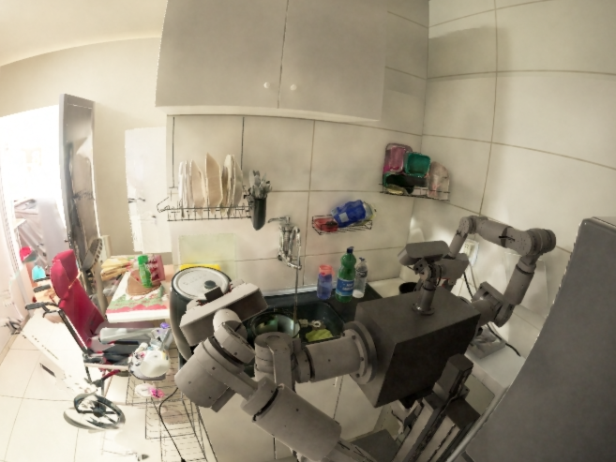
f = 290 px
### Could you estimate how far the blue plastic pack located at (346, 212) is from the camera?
That's 134 centimetres.

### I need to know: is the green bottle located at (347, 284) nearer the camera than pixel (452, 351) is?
No.

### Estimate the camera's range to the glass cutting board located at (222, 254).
Depth: 127 centimetres.

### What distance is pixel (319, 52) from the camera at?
Approximately 82 centimetres.

